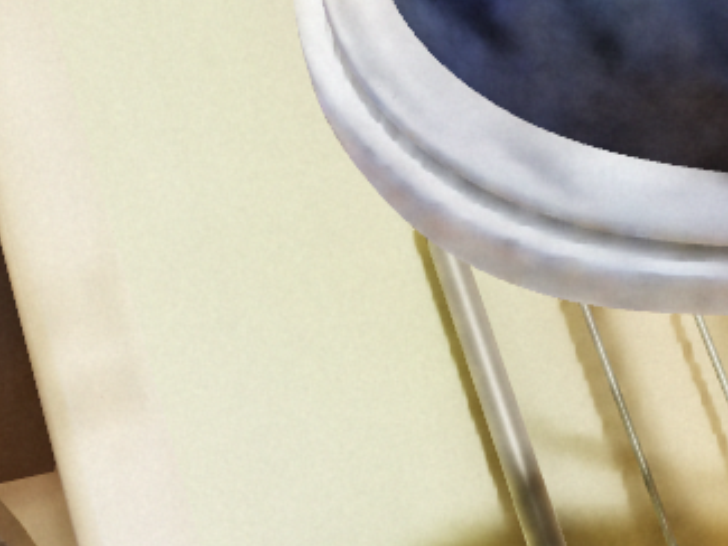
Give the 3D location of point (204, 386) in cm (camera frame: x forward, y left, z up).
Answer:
(54.2, 4.6, -3.3)

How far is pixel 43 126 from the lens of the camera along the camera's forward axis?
57.7cm

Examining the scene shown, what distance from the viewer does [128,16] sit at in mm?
602

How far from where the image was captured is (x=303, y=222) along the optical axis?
1.882ft

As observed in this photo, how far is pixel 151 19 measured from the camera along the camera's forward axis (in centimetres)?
60.3

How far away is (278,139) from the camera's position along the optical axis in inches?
23.11

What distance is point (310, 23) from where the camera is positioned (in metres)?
0.287

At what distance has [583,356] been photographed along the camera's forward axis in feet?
1.854

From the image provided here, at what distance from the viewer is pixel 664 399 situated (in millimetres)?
562

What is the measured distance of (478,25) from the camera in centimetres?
26.2
